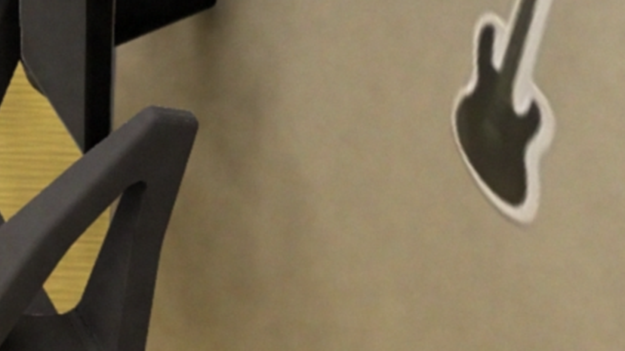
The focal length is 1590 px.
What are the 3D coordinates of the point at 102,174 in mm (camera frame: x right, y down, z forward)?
(-39, 0, 297)

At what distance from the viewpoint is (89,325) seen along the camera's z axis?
0.337 metres

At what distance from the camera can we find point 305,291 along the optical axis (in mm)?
344

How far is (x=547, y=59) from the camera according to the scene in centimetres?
22.9

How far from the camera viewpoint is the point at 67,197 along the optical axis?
29.7 centimetres

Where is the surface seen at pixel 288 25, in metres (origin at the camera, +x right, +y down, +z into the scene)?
(-0.005, -0.028, 0.298)

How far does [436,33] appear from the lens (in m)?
0.252

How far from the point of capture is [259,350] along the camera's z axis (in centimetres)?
38.6

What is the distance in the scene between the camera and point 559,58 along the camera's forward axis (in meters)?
0.226

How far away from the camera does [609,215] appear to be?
0.757 feet

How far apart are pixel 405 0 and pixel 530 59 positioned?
1.24 inches

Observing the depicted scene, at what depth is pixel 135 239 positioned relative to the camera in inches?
12.51

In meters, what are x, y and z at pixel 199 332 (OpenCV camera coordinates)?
(-0.030, 0.042, 0.423)

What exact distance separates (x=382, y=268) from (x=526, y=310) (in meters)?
0.047
